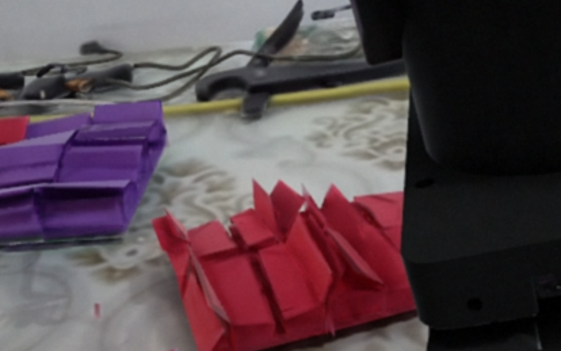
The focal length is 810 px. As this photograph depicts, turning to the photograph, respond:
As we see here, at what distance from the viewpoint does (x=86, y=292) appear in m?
0.458

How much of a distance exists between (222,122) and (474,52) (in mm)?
570

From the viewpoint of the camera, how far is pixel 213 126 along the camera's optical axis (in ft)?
2.291

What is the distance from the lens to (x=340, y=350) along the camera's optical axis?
0.379 m

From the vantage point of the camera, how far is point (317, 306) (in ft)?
1.209

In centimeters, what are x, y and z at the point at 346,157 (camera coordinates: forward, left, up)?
(59.7, -4.7, 1.2)

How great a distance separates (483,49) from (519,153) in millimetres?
20

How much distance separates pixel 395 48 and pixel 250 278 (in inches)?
9.83

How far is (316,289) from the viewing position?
1.239ft

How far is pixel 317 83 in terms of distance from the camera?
0.721 meters

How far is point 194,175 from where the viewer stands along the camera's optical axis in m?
0.602

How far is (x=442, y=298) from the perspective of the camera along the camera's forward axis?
13.1 centimetres

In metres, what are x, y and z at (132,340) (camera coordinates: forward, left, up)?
(0.406, 0.076, -0.085)

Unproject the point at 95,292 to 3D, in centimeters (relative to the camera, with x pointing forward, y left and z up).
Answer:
(45.7, 10.7, -6.7)

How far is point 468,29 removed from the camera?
0.461ft
